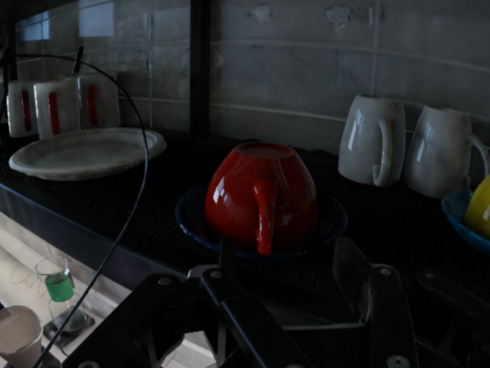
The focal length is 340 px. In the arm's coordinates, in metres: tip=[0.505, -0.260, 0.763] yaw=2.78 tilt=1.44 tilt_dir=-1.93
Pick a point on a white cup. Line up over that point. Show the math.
White cup: at (436, 160)
Going straight down, the gripper lands: below the image
Error right in the image ≈ 0.205 m
Error up in the image ≈ 0.177 m
Image right, in the arm's axes = (cos(yaw), sin(yaw)) = (cos(2.78), sin(2.78)) = (-0.935, 0.354)
Image up, in the arm's axes = (-sin(yaw), cos(yaw)) = (-0.354, -0.935)
Move = error right * image right + error up * image up = 0.205 * (-0.935, 0.354) + 0.177 * (-0.354, -0.935) = (-0.254, -0.093) m
Target = tip + move = (0.505, -0.260) + (-0.254, -0.093) = (0.251, -0.353) m
Distance to move = sqrt((-0.254)^2 + (-0.093)^2) = 0.270 m
Lined up before the move (within 0.02 m)? 0.270 >= 0.02, so no
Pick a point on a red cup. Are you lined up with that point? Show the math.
Red cup: at (250, 186)
Going straight down, the gripper lands: below the image
Error right in the image ≈ -0.015 m
Error up in the image ≈ 0.066 m
Image right, in the arm's axes = (cos(yaw), sin(yaw)) = (cos(2.78), sin(2.78)) = (-0.935, 0.354)
Image up, in the arm's axes = (-sin(yaw), cos(yaw)) = (-0.354, -0.935)
Move = error right * image right + error up * image up = -0.015 * (-0.935, 0.354) + 0.066 * (-0.354, -0.935) = (-0.009, -0.067) m
Target = tip + move = (0.505, -0.260) + (-0.009, -0.067) = (0.496, -0.327) m
Distance to move = sqrt((-0.009)^2 + (-0.067)^2) = 0.068 m
Lined up (within 0.02 m)? 0.068 >= 0.02, so no
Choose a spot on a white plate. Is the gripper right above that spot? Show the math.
White plate: at (115, 151)
Going straight down, the gripper lands: below the image
Error right in the image ≈ -0.197 m
Error up in the image ≈ 0.304 m
Image right, in the arm's axes = (cos(yaw), sin(yaw)) = (cos(2.78), sin(2.78)) = (-0.935, 0.354)
Image up, in the arm's axes = (-sin(yaw), cos(yaw)) = (-0.354, -0.935)
Move = error right * image right + error up * image up = -0.197 * (-0.935, 0.354) + 0.304 * (-0.354, -0.935) = (0.077, -0.354) m
Target = tip + move = (0.505, -0.260) + (0.077, -0.354) = (0.582, -0.614) m
Distance to move = sqrt(0.077^2 + (-0.354)^2) = 0.362 m
Lined up (within 0.02 m)? 0.362 >= 0.02, so no
